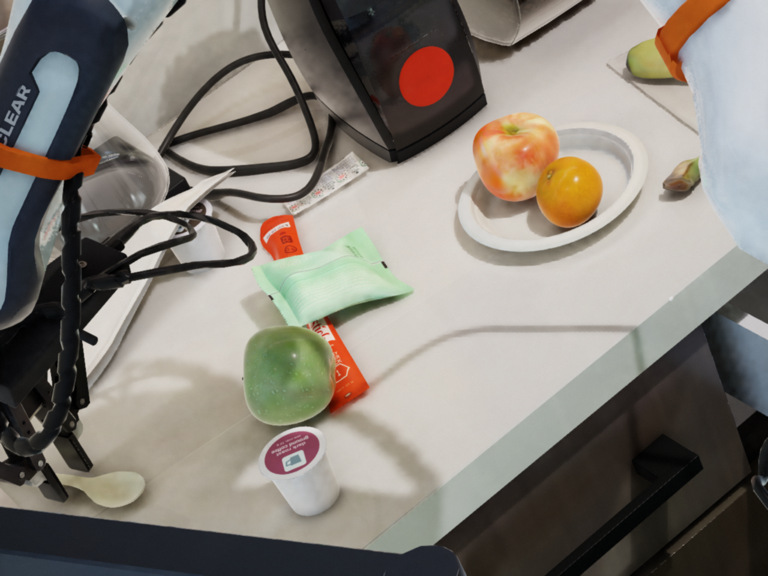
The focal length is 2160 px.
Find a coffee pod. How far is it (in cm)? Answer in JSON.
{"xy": [296, 449], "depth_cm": 148.1}
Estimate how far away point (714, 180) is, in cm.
102.0
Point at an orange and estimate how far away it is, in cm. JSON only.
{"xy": [567, 187], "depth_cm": 160.5}
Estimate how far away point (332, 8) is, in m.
1.68
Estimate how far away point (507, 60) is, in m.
1.84
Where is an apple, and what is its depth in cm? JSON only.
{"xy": [532, 141], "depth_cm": 163.7}
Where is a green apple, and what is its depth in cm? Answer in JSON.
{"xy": [288, 365], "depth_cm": 153.4}
